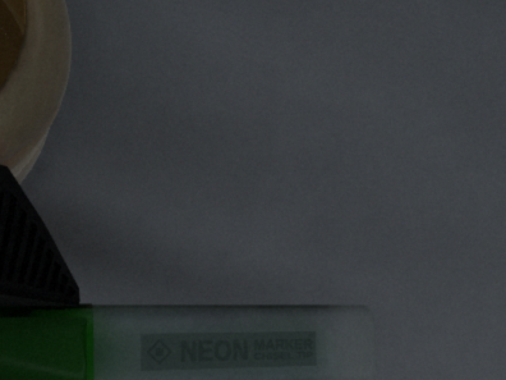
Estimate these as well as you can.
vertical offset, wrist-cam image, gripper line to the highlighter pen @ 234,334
0.005 meters up

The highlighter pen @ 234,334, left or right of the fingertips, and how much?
0.048 meters to the right

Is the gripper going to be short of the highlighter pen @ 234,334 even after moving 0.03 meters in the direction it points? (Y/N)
N

